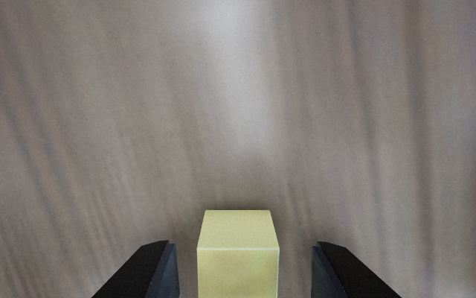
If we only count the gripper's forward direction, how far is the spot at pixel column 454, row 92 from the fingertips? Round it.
~2 centimetres
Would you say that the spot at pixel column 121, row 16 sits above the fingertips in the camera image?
yes
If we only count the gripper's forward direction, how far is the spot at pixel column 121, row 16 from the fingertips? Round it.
~2 centimetres
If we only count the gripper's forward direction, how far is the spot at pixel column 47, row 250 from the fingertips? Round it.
~2 centimetres
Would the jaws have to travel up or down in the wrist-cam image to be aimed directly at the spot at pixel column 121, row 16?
up
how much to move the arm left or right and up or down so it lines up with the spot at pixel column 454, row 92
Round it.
right 9 centimetres, up 6 centimetres
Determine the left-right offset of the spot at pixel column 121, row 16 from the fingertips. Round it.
left 5 centimetres
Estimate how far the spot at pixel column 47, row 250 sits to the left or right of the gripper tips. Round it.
left 9 centimetres
